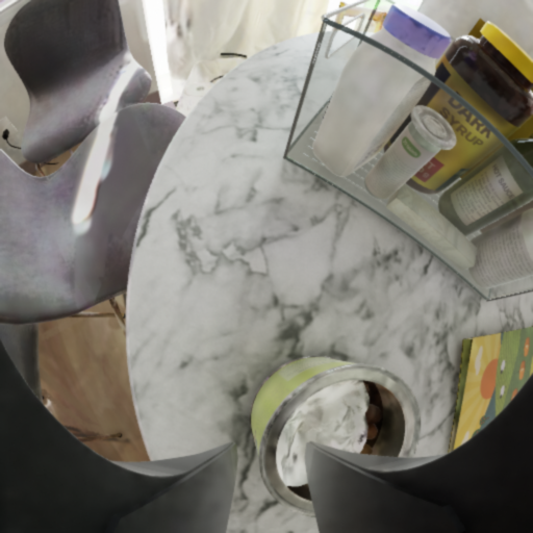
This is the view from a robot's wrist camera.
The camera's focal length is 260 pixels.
approach-axis distance from the jaw tips to the clear organizer tray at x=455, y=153 = 4.5 cm
Wrist camera up/down from the gripper's centerline toward the clear organizer tray = up
the clear organizer tray L/R of the fingertips = right
